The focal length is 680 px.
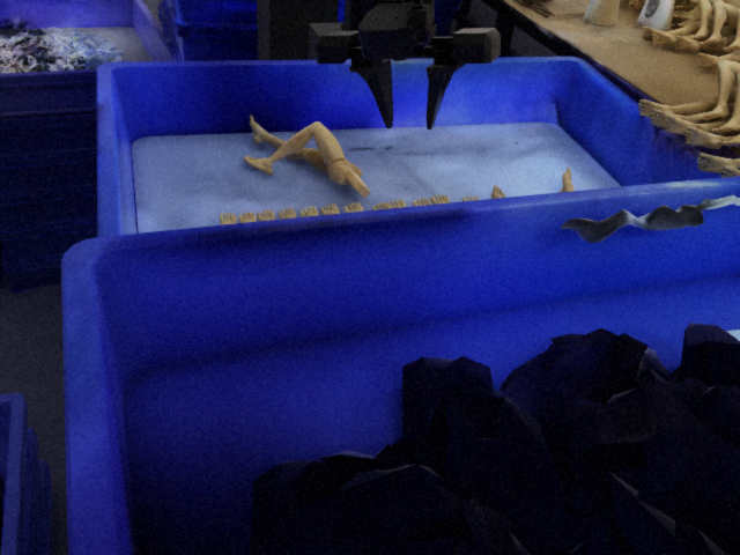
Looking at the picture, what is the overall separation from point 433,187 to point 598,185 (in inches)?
9.22

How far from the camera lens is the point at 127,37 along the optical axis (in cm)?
197.0

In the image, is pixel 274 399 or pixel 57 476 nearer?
pixel 274 399

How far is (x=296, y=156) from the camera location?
854 millimetres

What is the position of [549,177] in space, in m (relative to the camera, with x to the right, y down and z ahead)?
(0.242, -0.135, 0.912)

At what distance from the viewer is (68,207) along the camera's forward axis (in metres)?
1.632

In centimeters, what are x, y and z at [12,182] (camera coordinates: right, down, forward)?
(-81.4, -21.7, 154.2)

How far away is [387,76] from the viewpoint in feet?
2.438

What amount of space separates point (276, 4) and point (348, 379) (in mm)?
1065

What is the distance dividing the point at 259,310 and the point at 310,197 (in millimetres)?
371

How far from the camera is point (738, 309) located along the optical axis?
58.4 centimetres

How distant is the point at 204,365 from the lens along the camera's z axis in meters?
0.455

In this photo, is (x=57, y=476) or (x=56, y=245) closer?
(x=57, y=476)

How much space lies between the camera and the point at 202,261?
41.9 centimetres

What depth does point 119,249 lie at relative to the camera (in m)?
0.396

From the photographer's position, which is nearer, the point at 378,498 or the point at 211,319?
the point at 378,498

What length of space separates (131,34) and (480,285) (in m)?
1.827

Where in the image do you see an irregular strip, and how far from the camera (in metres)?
(659, 216), 0.513 metres
